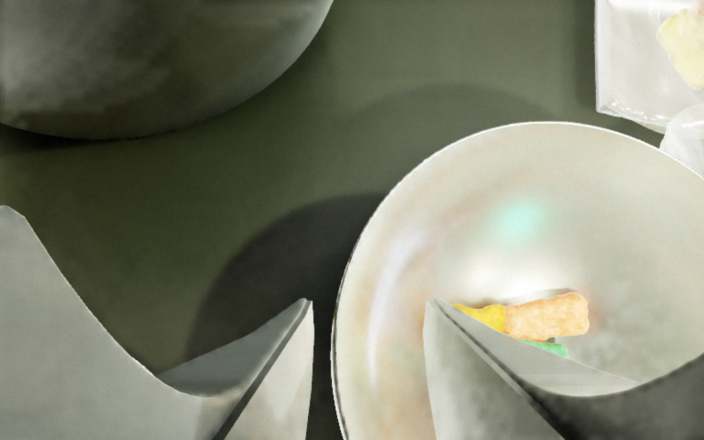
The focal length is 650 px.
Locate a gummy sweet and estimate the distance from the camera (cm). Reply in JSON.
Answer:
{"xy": [566, 320], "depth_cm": 20.5}

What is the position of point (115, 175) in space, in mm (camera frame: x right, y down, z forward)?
(-77, -14, 213)

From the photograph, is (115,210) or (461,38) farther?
(461,38)

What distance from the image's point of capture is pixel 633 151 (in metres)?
0.18

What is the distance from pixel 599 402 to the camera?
1.98 inches

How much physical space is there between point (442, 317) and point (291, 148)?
0.411 feet

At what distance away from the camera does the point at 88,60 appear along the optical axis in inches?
6.05

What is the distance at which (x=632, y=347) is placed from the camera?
0.672ft

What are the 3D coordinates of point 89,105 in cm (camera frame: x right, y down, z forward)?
(-7.3, -3.2, 18.3)

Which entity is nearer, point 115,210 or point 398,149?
point 115,210

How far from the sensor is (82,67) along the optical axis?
0.16 meters

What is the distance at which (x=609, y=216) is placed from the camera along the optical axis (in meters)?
0.20

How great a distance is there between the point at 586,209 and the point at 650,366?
0.05m

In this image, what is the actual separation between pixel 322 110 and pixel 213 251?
2.49 inches

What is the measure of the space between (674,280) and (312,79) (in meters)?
0.14

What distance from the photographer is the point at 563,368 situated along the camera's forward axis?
77 mm

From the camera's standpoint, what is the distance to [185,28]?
0.15 meters

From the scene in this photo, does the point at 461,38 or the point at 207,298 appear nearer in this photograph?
the point at 207,298
